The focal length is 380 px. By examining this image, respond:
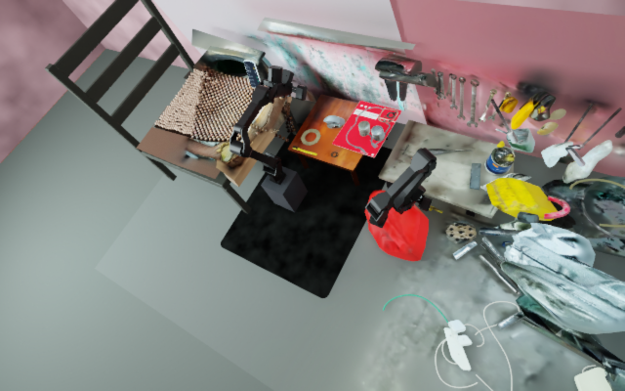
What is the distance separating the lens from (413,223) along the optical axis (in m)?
1.75

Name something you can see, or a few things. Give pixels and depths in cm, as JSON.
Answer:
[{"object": "red rectangular sheet", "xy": [351, 136], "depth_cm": 190.3}, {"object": "blue grease tin", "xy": [493, 165], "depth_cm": 165.0}, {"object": "brown bead seat mat", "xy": [171, 109], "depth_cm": 207.1}]

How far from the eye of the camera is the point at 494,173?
1678 mm

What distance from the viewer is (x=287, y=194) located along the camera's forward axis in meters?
1.89

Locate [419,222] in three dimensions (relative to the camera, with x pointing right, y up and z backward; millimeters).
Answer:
(498, -125, -1752)

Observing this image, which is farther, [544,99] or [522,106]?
[522,106]

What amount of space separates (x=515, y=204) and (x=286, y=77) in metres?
1.09

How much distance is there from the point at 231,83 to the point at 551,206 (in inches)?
63.94

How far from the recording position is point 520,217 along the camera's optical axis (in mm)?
1492

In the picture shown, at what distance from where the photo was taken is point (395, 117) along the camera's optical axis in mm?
1885

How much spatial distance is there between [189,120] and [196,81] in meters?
0.25

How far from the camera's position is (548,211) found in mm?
1493

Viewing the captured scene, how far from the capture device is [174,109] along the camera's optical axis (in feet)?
6.77

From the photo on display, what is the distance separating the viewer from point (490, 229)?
1648 millimetres

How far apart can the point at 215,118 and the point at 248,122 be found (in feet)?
1.82

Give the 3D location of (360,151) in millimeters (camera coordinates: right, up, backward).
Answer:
(237, 218, -1846)

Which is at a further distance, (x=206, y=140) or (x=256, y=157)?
(x=206, y=140)

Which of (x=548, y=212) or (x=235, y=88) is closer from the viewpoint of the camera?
(x=548, y=212)
